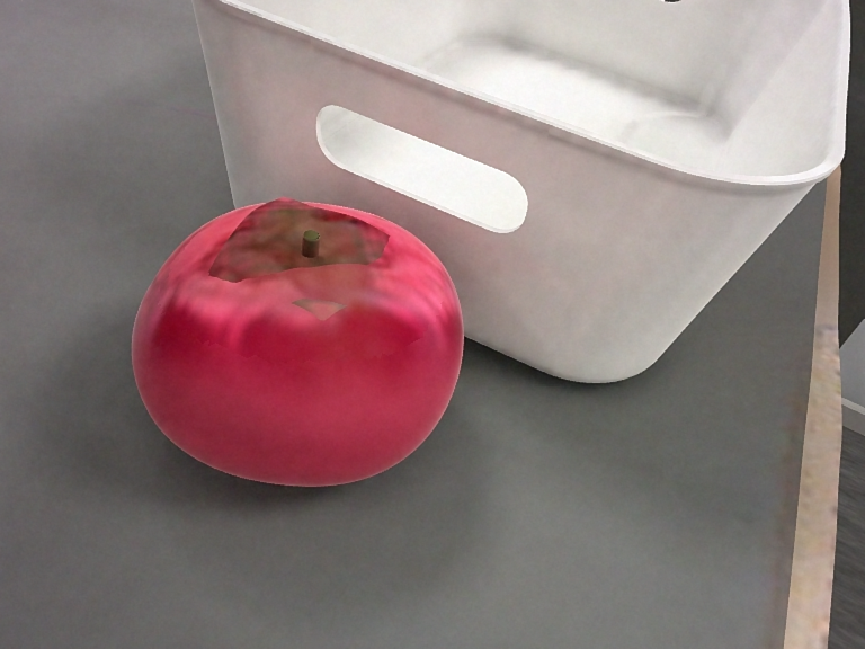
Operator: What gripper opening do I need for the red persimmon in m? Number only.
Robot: 0.077
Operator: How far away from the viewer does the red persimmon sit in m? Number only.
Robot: 0.154
